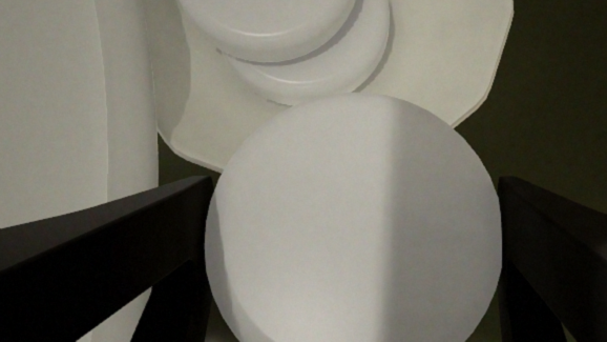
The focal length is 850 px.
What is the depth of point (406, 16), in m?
0.222
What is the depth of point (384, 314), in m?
0.118
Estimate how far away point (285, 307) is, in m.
0.118
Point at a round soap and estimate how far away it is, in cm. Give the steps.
Position in the image: (305, 215)
Endpoints: (207, 217), (500, 217)
Span in the image = 500 − 207 = 293 px
Real span ≈ 4.2 cm
Depth = focal length × real span / span in the image = 850 × 4.2 / 293 = 12.2 cm
